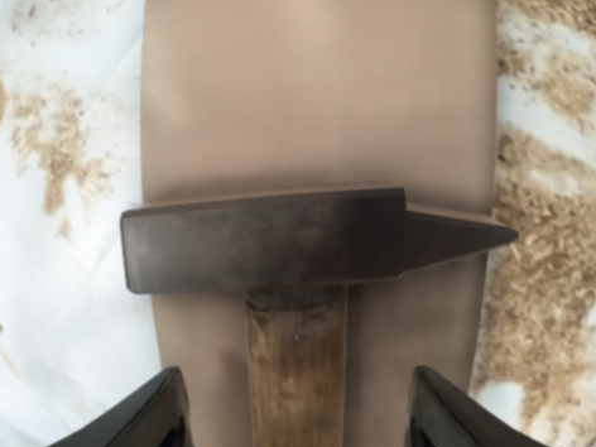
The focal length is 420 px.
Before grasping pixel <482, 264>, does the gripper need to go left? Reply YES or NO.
NO
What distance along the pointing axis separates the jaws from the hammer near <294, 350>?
That'd be 1.5 centimeters.
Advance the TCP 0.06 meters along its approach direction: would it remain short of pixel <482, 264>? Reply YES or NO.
NO
